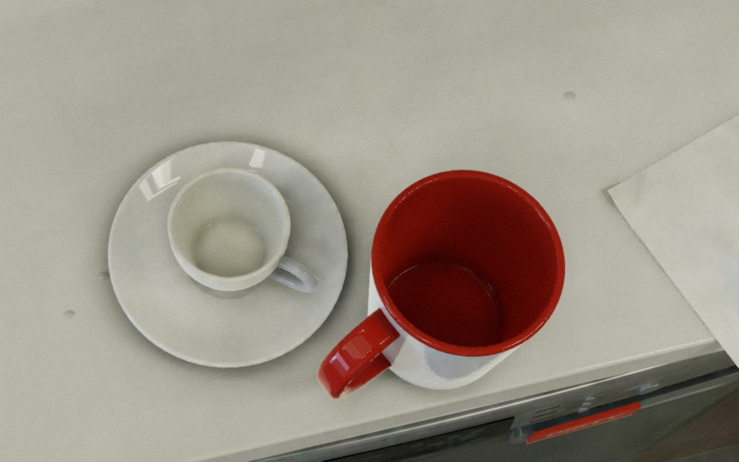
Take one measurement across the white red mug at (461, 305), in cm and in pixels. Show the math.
Actual size ≈ 8.2 cm
Endpoints: (370, 268), (532, 335)
Apparent size = sqrt((532 - 370)^2 + (335 - 268)^2) = 175 px
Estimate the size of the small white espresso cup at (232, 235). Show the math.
Actual size ≈ 6.4 cm
Endpoints: (206, 171), (253, 284)
Apparent size = sqrt((253 - 206)^2 + (284 - 171)^2) = 122 px
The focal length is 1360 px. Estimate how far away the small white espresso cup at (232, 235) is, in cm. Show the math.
Distance = focal length * actual size / apparent size = 1360 * 6.4 / 122 = 71.3 cm
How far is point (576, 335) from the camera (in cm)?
75.3
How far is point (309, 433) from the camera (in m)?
0.721
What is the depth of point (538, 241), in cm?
67.1
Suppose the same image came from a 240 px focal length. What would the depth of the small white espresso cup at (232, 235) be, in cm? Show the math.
Distance = focal length * actual size / apparent size = 240 * 6.4 / 122 = 12.6 cm
